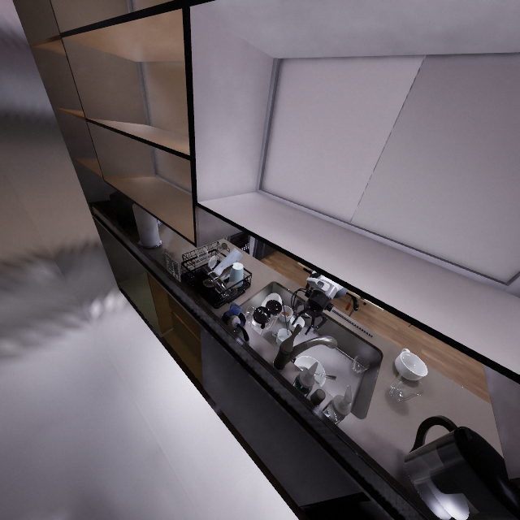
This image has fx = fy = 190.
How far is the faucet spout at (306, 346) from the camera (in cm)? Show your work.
Real size ≈ 25.5 cm
Edges: (274, 359), (331, 337)
Size in pixels = √((331 - 274)² + (359 - 337)²) = 61 px
Depth = focal length × real size / size in pixels = 190 × 25.5 / 61 = 79.4 cm
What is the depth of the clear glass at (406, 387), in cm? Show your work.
Real size ≈ 13.2 cm
Edges: (394, 400), (417, 377)
Size in pixels = √((417 - 394)² + (400 - 377)²) = 33 px
Depth = focal length × real size / size in pixels = 190 × 13.2 / 33 = 76.0 cm
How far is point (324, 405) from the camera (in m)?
0.747
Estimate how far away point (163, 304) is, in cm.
154.8
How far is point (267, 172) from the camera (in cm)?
76.7
